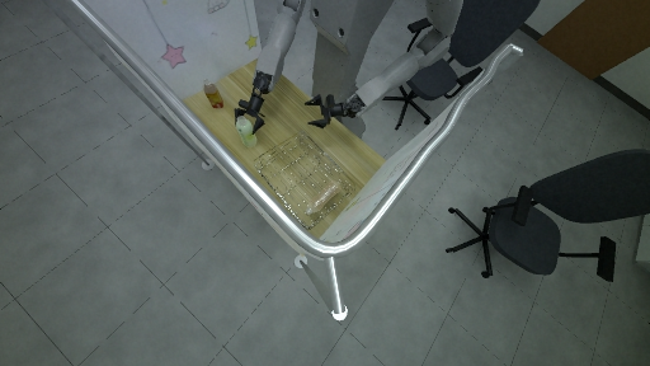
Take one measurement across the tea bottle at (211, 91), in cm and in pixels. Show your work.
True span ≈ 15.1 cm
Endpoints: (205, 79), (219, 108)
Span in pixels = √((219 − 205)² + (108 − 79)²) = 32 px
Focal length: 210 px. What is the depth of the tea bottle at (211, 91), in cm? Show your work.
Depth = focal length × true span / span in pixels = 210 × 15.1 / 32 = 99.1 cm
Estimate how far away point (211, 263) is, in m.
1.549
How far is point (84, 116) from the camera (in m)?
1.739
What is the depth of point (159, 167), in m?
1.704
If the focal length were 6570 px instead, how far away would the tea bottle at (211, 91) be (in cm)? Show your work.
Depth = focal length × true span / span in pixels = 6570 × 15.1 / 32 = 3100.2 cm
